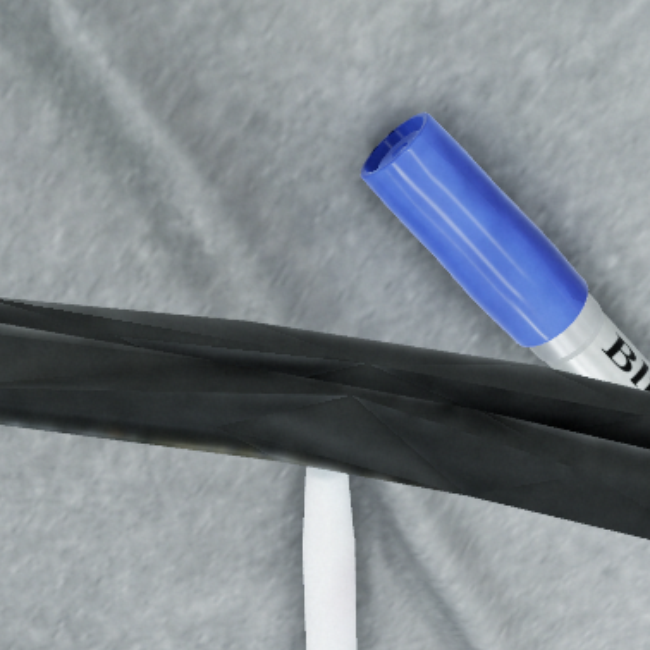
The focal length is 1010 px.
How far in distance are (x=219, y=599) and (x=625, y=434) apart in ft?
0.61

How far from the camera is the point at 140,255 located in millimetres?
190

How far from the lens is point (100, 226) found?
18.8 cm

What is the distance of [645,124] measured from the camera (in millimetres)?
175

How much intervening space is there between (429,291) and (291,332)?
0.14 metres

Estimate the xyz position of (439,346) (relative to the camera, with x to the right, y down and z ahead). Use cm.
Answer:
(2.2, 0.4, 19.6)

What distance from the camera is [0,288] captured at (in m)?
0.19

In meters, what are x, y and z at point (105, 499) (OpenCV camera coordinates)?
(-0.045, 0.035, 0.215)

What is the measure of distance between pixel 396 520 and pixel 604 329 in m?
0.06

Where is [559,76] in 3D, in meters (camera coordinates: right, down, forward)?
(0.041, -0.043, 0.171)

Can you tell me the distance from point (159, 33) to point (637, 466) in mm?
137

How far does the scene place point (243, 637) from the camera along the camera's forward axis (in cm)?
23.1

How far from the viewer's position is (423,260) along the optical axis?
188 millimetres

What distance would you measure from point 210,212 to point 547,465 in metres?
0.13

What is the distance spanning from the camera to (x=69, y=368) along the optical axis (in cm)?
4.9

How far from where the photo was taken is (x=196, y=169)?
0.574 ft

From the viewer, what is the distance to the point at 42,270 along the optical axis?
0.626 ft
